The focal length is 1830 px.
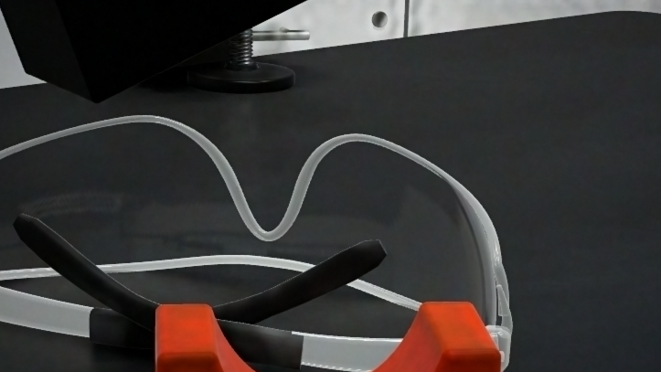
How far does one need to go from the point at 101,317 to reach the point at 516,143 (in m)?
0.242

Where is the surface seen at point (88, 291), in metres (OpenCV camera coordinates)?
(-0.054, 0.023, 0.406)

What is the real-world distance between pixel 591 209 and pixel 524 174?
4.5 cm

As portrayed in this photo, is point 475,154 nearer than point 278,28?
Yes

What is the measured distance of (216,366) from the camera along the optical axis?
0.320 metres

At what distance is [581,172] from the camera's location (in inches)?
22.89

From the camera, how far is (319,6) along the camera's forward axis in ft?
6.468

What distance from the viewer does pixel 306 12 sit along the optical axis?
1968mm

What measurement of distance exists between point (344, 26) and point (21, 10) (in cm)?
170.3

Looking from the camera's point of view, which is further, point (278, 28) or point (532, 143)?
point (278, 28)

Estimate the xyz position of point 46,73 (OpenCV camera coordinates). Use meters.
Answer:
(-0.046, -0.018, 0.297)

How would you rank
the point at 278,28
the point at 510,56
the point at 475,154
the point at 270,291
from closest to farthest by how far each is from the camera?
1. the point at 270,291
2. the point at 475,154
3. the point at 510,56
4. the point at 278,28

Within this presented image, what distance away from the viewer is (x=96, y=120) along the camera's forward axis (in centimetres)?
63.9

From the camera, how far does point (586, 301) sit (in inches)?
17.78

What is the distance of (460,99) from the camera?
2.263 feet

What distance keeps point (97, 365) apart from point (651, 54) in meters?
0.448

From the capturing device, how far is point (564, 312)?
0.443 m

